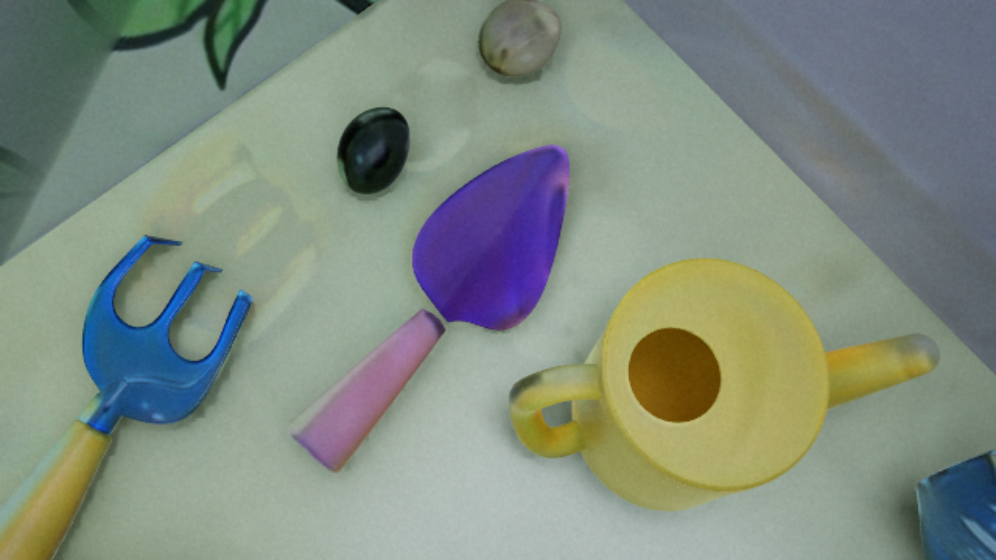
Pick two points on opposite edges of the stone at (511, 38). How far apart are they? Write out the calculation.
Real size ≈ 4.8 cm
Edges: (478, 38), (559, 38)
Size in the image = 559 - 478 = 81 px
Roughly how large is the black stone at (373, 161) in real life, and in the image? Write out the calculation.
Real size ≈ 4.8 cm
Edges: (373, 107), (373, 194)
Size in the image = 194 - 107 = 87 px
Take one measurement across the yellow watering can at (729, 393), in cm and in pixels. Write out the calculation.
Real size ≈ 9.6 cm
Edges: (647, 275), (784, 472)
Size in the image = sqrt((784 - 647)^2 + (472 - 275)^2) = 240 px
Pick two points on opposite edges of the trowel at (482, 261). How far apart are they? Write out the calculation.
Real size ≈ 9.5 cm
Edges: (470, 323), (503, 160)
Size in the image = sqrt((503 - 470)^2 + (323 - 160)^2) = 166 px
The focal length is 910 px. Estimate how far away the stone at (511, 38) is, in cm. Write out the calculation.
Distance = focal length * real size / size in the image = 910 * 4.8 / 81 = 53.9 cm
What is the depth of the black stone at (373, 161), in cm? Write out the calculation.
Distance = focal length * real size / size in the image = 910 * 4.8 / 87 = 50.2 cm
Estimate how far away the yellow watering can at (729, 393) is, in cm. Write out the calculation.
Distance = focal length * real size / size in the image = 910 * 9.6 / 240 = 36.4 cm
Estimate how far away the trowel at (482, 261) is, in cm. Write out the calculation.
Distance = focal length * real size / size in the image = 910 * 9.5 / 166 = 52.1 cm
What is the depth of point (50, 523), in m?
0.433
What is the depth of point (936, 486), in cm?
41.8
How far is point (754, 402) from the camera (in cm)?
37.1
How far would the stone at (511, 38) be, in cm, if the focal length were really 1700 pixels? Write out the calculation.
Distance = focal length * real size / size in the image = 1700 * 4.8 / 81 = 100.7 cm
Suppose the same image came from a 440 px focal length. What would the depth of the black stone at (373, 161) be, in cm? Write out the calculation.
Distance = focal length * real size / size in the image = 440 * 4.8 / 87 = 24.3 cm
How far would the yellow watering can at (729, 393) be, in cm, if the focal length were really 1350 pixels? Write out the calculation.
Distance = focal length * real size / size in the image = 1350 * 9.6 / 240 = 54.0 cm
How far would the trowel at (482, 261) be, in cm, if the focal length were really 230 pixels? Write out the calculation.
Distance = focal length * real size / size in the image = 230 * 9.5 / 166 = 13.2 cm
